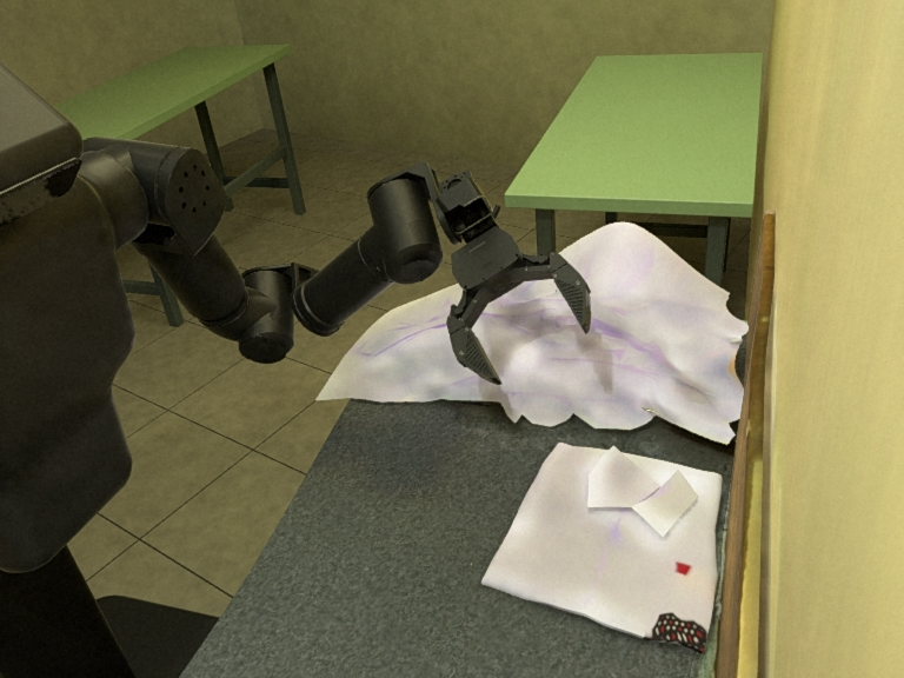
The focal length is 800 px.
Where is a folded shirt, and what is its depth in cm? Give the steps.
Position in the image: (629, 520)
Edges: (516, 514), (716, 565)
Size in the image = √((716 - 516)² + (565 - 514)²) = 206 px
Real size ≈ 23.4 cm
Distance from the camera = focal length × real size / size in the image = 800 × 23.4 / 206 = 90.9 cm
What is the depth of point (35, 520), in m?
0.76
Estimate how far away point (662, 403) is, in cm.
104.1
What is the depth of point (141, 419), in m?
2.53
